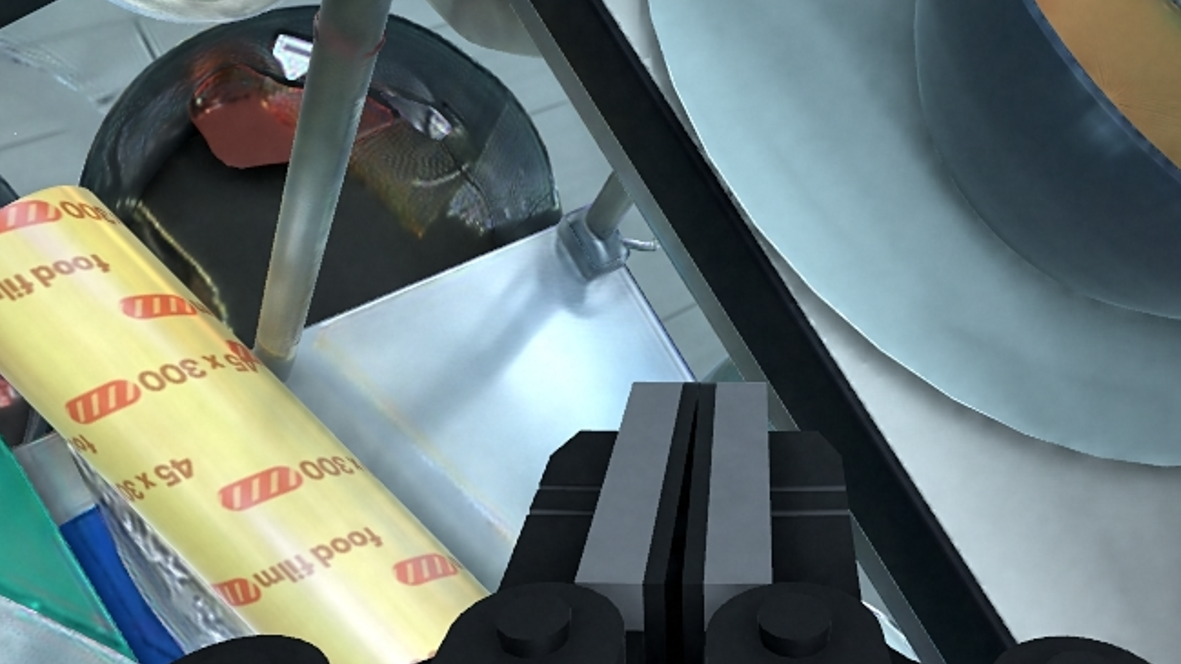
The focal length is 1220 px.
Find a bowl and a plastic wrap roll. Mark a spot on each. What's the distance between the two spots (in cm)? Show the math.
Bowl: at (1105, 26), depth ≈ 32.6 cm
Plastic wrap roll: at (306, 546), depth ≈ 66.0 cm
Offset across the image ≈ 41.5 cm
Depth offset = 66.0 - 32.6 = 33.4 cm
Total distance = sqrt(offset across the image^2 + depth offset^2) = sqrt(41.5^2 + 33.4^2) = 53.3 cm
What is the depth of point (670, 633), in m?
0.094
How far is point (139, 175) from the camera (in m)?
1.258
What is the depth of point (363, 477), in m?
0.703
